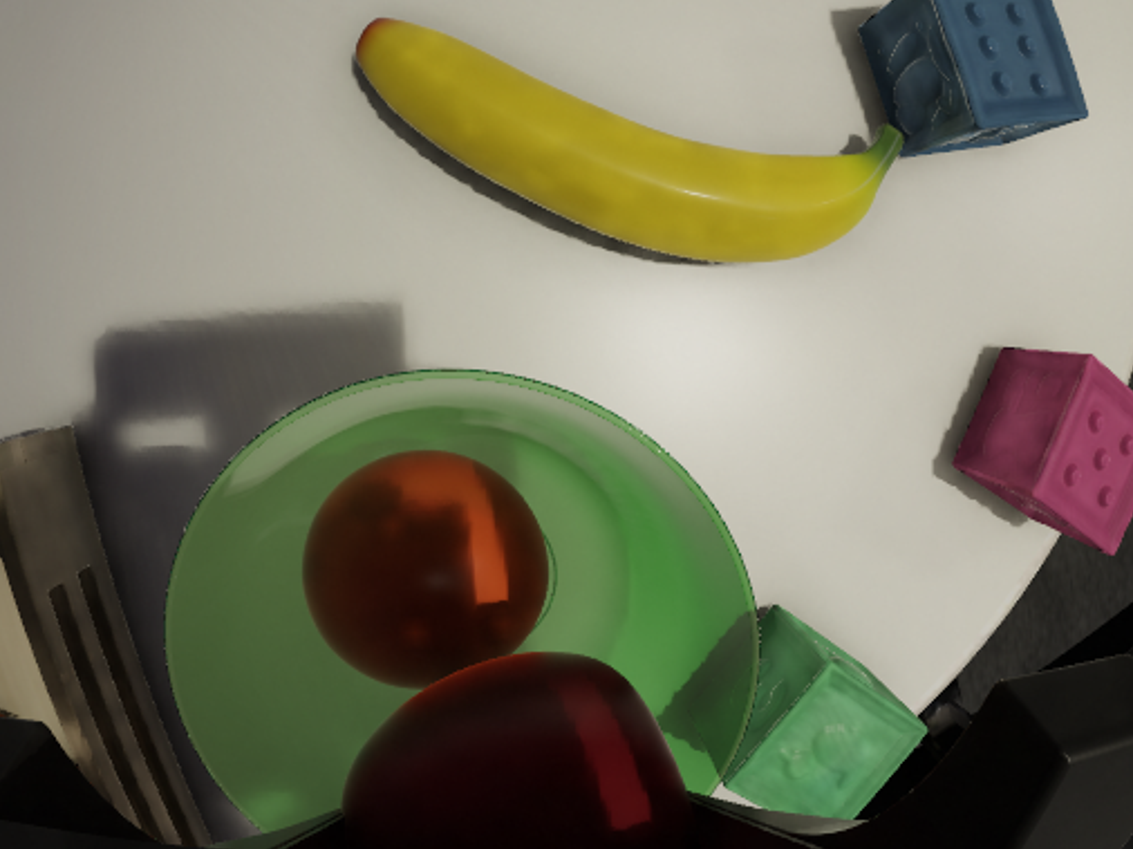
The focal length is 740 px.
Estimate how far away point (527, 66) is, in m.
0.219
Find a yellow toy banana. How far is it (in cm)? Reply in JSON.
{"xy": [493, 115], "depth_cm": 19.1}
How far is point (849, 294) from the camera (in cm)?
23.8
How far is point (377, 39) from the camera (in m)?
0.195
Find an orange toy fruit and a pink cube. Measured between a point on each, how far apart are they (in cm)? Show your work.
Orange toy fruit: at (417, 594), depth ~ 18.1 cm
Pink cube: at (1098, 458), depth ~ 19.9 cm
Offset in the image plane ~ 22.9 cm
Depth offset = 19.9 - 18.1 = 1.8 cm
Total distance = sqrt(offset in the image plane**2 + depth offset**2) = sqrt(22.9**2 + 1.8**2) = 23.0 cm
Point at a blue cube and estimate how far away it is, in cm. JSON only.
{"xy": [993, 75], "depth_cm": 17.2}
